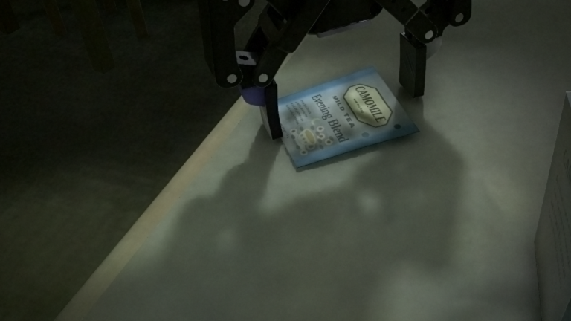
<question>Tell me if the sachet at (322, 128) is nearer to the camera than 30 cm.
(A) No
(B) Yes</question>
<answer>(A)</answer>
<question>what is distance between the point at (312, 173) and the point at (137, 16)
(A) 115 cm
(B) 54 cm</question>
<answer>(A)</answer>
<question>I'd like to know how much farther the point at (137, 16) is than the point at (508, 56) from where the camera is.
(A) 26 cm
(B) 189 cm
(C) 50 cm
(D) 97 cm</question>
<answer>(D)</answer>
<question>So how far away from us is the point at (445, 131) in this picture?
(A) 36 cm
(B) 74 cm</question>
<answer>(A)</answer>
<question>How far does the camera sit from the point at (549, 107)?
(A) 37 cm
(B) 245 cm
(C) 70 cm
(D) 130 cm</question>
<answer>(A)</answer>
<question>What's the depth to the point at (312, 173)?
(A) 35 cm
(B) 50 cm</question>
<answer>(A)</answer>
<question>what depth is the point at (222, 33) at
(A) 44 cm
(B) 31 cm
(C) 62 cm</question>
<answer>(B)</answer>
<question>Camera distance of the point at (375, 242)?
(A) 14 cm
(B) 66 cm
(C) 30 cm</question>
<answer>(C)</answer>
